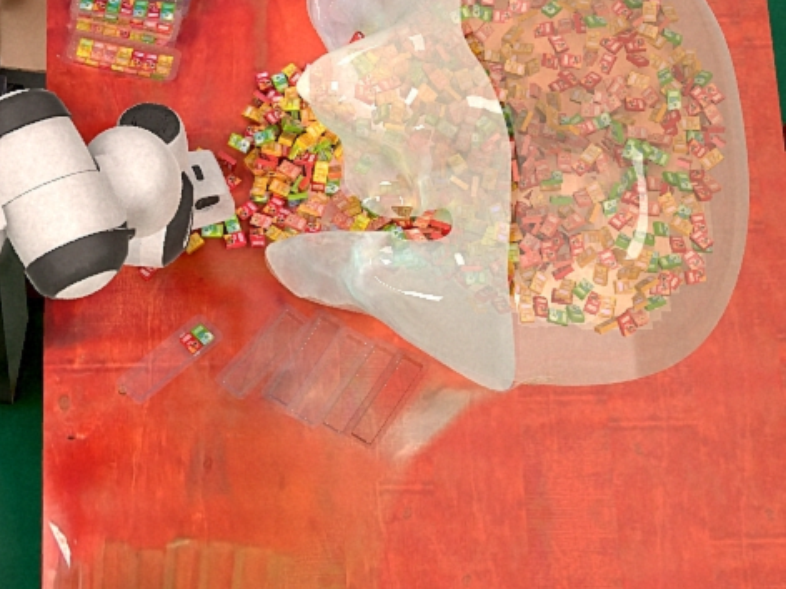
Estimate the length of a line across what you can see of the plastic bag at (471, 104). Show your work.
True span ≈ 56.6 cm
Edge pixels: (296, 86), (744, 132)
Span in pixels = √((744 - 296)² + (132 - 86)²) = 450 px
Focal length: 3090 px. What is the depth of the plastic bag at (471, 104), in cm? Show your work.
Depth = focal length · true span / span in pixels = 3090 · 56.6 / 450 = 388.7 cm
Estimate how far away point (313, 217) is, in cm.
375.6
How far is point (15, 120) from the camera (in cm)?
310.0
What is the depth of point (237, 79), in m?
3.877
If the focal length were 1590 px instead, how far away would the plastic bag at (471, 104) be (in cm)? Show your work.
Depth = focal length · true span / span in pixels = 1590 · 56.6 / 450 = 200.0 cm
